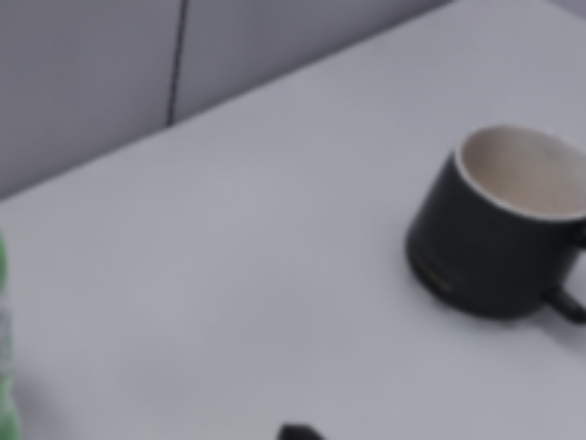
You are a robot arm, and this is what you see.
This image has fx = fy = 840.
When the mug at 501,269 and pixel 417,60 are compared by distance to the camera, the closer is the mug at 501,269.
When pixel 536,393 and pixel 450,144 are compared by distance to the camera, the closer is pixel 536,393.
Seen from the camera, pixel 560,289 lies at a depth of 57 cm.
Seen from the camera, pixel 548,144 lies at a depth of 58 cm.
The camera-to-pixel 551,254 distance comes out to 54 cm.
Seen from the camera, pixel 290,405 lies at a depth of 51 cm.
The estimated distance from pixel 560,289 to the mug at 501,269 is 4 cm.
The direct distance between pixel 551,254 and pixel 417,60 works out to 28 cm.
